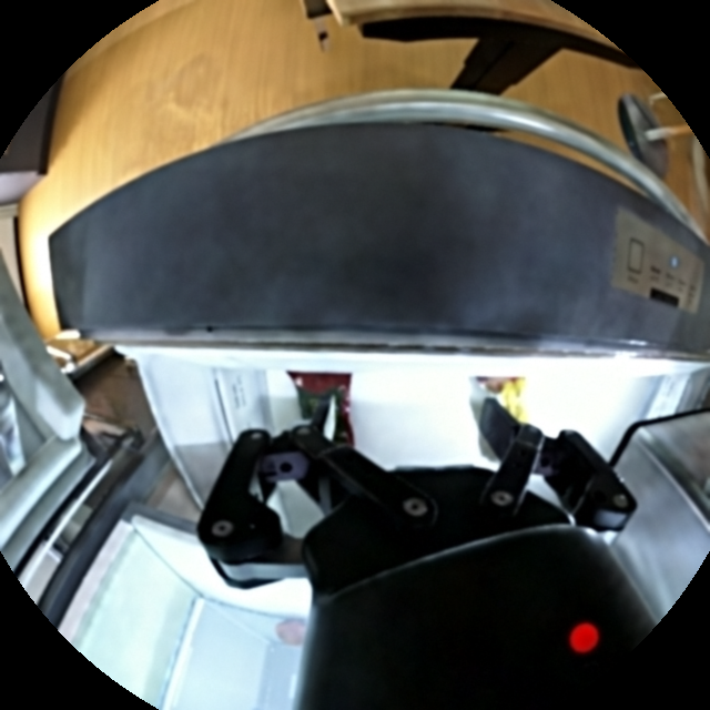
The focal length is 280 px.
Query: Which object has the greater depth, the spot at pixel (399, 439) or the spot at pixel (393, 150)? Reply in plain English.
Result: That's the spot at pixel (399, 439).
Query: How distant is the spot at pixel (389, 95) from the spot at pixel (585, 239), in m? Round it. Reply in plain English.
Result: Around 0.14 metres.
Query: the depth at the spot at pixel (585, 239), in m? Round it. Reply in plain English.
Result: About 0.10 metres from the camera.
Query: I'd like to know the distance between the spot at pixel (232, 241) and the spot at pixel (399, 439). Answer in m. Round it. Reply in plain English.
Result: I'd say 0.30 metres.
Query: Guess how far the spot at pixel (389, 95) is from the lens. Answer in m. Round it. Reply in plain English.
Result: Around 0.12 metres.
